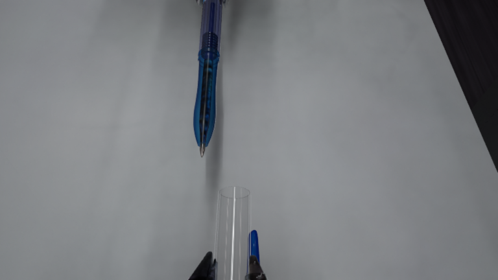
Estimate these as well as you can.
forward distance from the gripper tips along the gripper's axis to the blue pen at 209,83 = 6.4 centimetres
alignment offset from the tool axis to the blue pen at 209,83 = left by 1.3 centimetres, up by 4.3 centimetres
